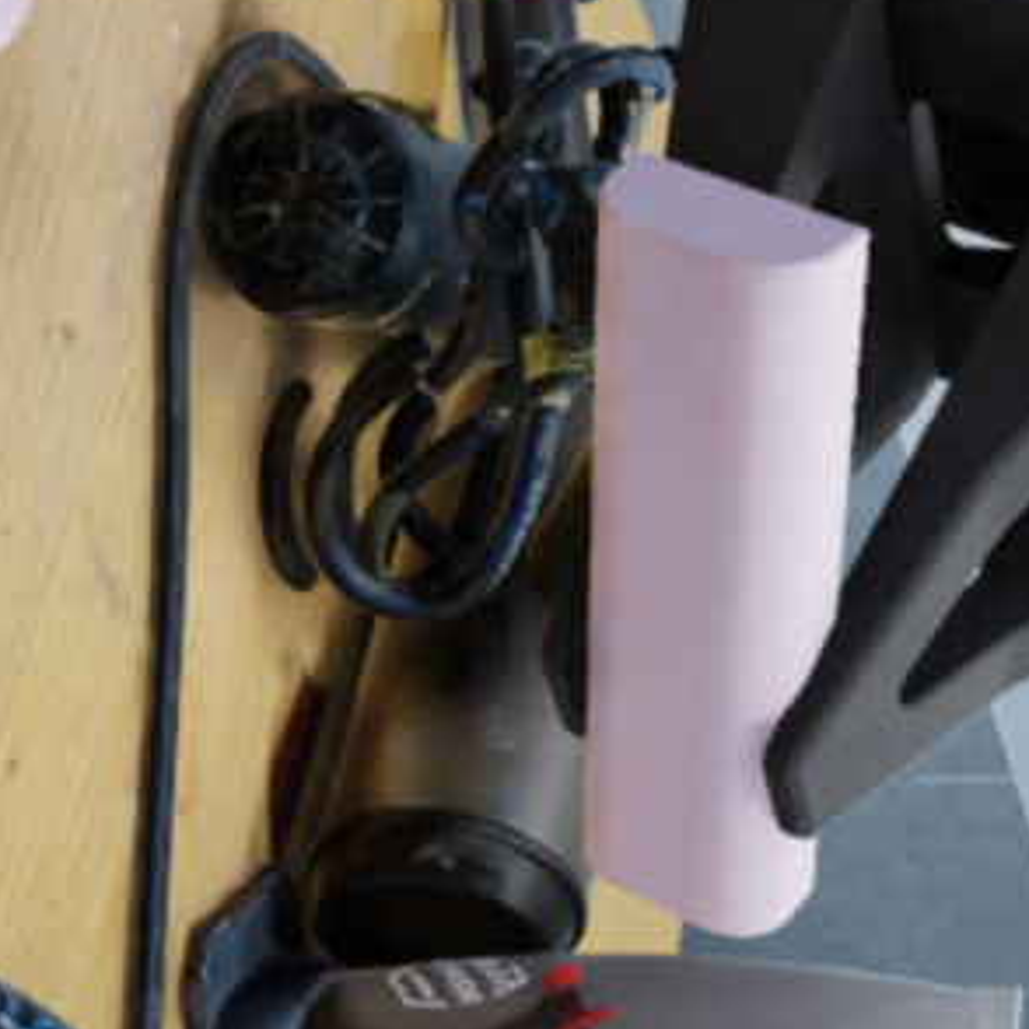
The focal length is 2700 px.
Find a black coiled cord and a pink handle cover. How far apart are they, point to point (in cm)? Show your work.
Black coiled cord: at (365, 579), depth: about 54.2 cm
Pink handle cover: at (761, 369), depth: about 22.5 cm
Gap across the image: about 9.5 cm
Depth gap = 54.2 - 22.5 = 31.7 cm
Total distance = sqrt(gap across the image^2 + depth gap^2) = sqrt(9.5^2 + 31.7^2) = 33.1 cm
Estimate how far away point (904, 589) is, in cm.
24.8
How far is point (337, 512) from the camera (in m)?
0.552
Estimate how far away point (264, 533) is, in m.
0.545
